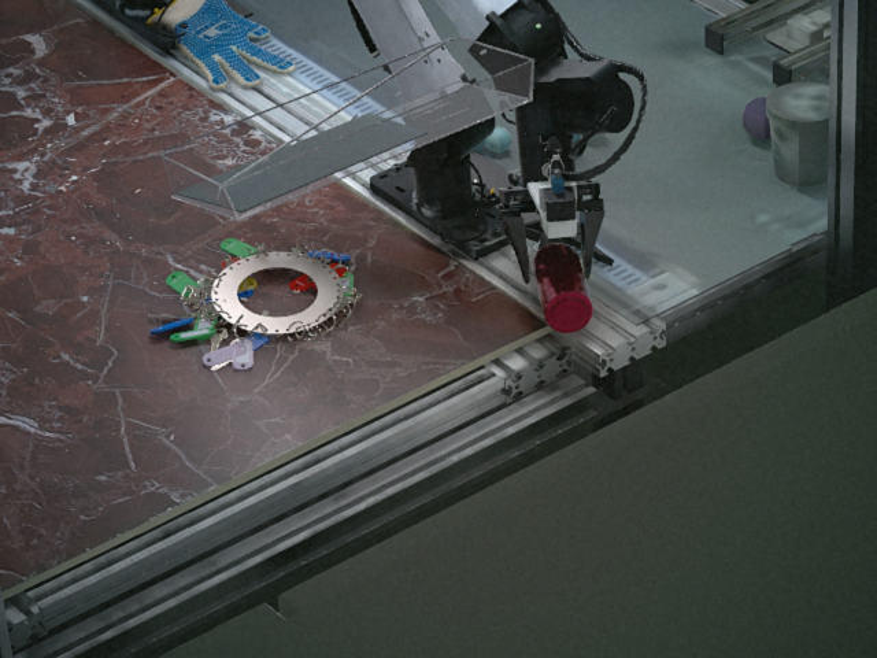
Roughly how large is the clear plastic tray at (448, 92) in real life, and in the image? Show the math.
Real size ~ 37.0 cm
Opposite edges: (171, 197), (528, 57)
Size in pixels = sqrt((528 - 171)**2 + (197 - 57)**2) = 383 px
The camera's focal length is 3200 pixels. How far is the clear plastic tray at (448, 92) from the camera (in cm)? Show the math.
Depth = focal length * real size / size in pixels = 3200 * 37.0 / 383 = 309.1 cm
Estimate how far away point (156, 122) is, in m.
3.740
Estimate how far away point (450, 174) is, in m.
3.479
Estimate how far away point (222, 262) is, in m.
3.482
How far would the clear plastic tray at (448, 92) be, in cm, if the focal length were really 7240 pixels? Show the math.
Depth = focal length * real size / size in pixels = 7240 * 37.0 / 383 = 699.4 cm
